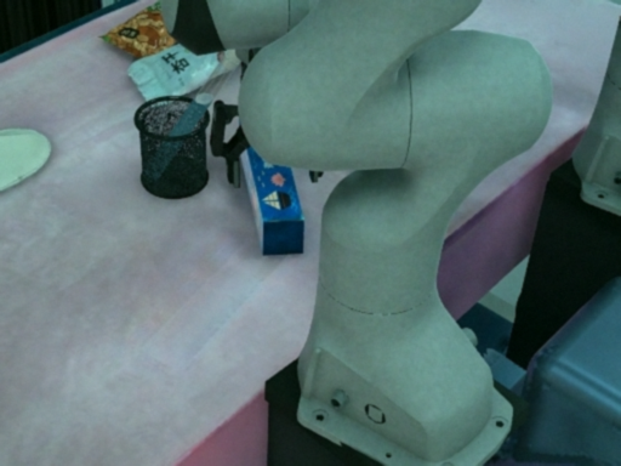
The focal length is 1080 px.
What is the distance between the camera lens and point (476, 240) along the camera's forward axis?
1.369 meters

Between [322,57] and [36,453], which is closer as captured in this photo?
[322,57]

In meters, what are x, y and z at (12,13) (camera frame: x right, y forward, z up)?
(-0.530, 1.915, 0.390)

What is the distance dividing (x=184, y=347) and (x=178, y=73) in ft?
1.598

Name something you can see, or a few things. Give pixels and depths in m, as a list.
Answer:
- black pen holder (180,181): 1.346 m
- long cylinder (201,104): 1.284 m

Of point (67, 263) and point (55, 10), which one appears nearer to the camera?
point (67, 263)

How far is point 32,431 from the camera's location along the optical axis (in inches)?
41.30

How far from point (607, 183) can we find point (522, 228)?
0.606ft

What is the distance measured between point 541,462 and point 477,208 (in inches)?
13.06

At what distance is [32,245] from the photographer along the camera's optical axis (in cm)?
125.1

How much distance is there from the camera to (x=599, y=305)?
117.5cm

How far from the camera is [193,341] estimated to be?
1.148 metres

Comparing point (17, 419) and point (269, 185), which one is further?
point (269, 185)

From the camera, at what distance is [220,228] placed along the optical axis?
128.7 centimetres

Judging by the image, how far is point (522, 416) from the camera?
1.070m

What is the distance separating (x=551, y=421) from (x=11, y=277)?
0.613m

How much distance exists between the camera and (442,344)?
0.998 meters

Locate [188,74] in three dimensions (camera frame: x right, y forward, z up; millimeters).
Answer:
(-168, 1485, 219)
